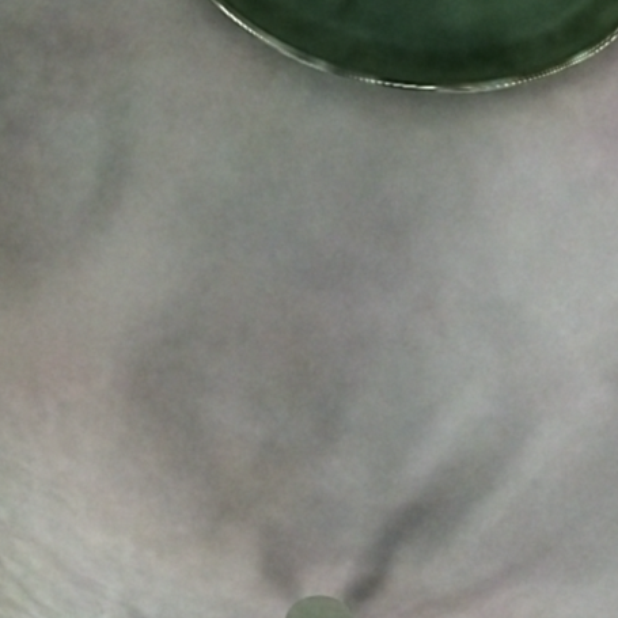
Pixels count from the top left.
[request] 2.5 in — is the spot at pixel [79, 364] closer than that to the camera?
[reply] no
[request] As seen in the photo, which lies farther from the camera: the spot at pixel [352, 459] or the spot at pixel [227, 156]?
[reply] the spot at pixel [352, 459]
[request] Say how far the spot at pixel [227, 156] is from the spot at pixel [189, 126].
[reply] ~0.5 in
[request] which of the spot at pixel [231, 352] and the spot at pixel [533, 29] does the camera see from farther away
[reply] the spot at pixel [231, 352]
[request] Is the spot at pixel [189, 126] more than 3 in from where the picture was taken?
[reply] yes
[request] I want to know how far the spot at pixel [529, 424] is from the camera.
[reply] ~5.7 in
[request] Estimate, in the real 3D scene, the distance from the spot at pixel [533, 29] to the spot at pixel [352, 459].
[reply] ~5.3 in
